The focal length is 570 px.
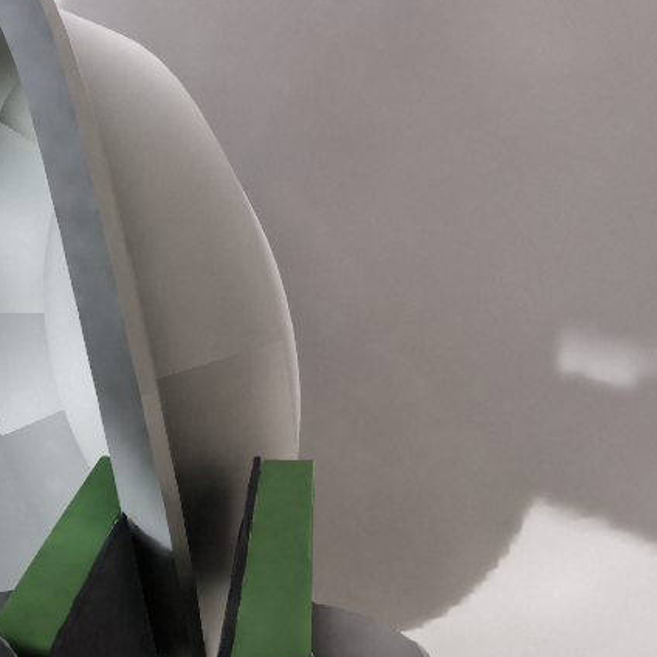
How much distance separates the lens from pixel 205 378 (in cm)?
7.3

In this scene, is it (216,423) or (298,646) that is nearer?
(298,646)

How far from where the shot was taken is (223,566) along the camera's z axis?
0.252ft

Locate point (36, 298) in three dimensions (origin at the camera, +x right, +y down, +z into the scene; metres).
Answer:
(-0.117, -0.013, 0.208)

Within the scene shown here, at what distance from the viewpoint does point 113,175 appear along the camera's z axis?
0.07 m

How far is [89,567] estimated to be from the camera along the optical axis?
51 mm

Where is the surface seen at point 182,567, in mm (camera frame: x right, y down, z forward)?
(-15, 25, 54)

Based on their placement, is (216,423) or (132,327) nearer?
(132,327)

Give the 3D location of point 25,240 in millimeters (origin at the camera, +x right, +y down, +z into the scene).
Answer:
(-117, -35, 198)

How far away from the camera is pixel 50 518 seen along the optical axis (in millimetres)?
198

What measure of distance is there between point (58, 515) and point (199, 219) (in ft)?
0.57

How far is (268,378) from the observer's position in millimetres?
86

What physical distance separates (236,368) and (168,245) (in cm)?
2.0

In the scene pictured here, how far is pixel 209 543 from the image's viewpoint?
0.07m

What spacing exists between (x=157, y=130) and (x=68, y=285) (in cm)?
13.1

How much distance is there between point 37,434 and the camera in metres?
0.21

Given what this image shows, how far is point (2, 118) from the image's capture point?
162 mm

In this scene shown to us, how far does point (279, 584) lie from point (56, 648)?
0.85 inches

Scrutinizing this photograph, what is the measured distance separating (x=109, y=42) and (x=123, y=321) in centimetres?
6.5

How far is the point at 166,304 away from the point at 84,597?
36 mm
